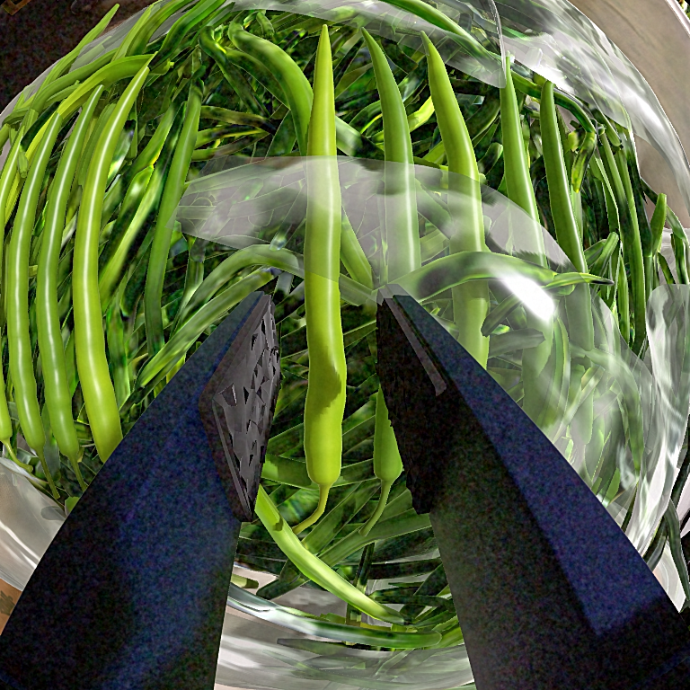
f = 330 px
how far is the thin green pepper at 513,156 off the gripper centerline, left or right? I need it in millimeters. 77 mm right, roughly.
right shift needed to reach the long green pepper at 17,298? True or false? False.
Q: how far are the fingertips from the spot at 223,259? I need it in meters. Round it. About 0.11 m.
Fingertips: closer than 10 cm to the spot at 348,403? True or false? True.
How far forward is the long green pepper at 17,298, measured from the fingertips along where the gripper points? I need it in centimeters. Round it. That'd be 3 cm.
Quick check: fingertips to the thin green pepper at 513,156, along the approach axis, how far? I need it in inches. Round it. The thin green pepper at 513,156: 2 in.
